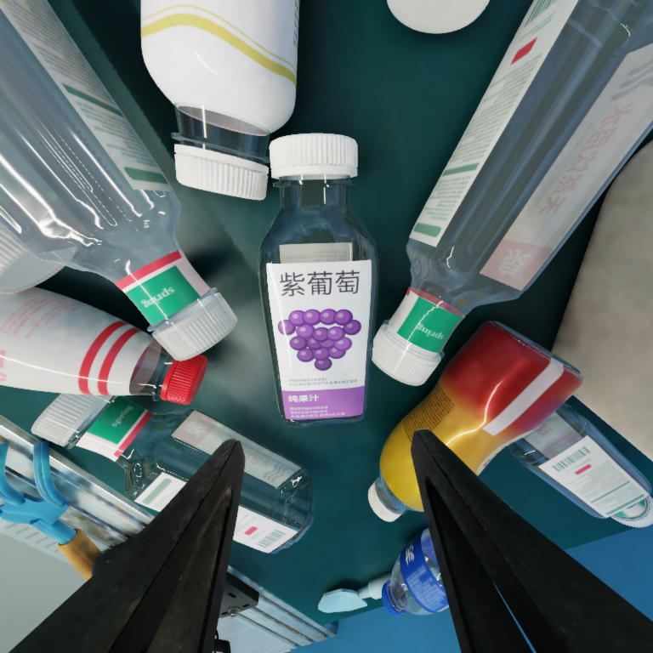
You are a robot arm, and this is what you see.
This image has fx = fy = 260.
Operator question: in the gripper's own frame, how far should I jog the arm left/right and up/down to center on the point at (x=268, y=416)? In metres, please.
Left 0.048 m and down 0.093 m

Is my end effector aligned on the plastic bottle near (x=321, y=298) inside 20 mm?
No

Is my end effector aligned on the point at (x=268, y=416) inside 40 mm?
No

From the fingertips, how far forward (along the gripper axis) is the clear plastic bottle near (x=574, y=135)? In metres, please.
0.059 m

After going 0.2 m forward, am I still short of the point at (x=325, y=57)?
No

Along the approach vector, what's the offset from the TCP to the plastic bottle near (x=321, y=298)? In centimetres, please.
4.8 cm

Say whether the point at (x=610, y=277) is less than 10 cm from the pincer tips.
No

